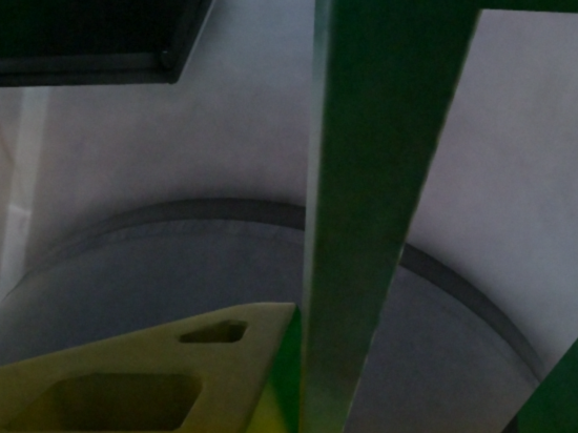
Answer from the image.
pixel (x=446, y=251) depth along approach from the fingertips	0.17 m.
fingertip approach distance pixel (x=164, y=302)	0.12 m.
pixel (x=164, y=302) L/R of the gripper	Left.
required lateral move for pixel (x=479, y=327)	Right.
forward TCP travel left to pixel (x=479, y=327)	0.14 m.
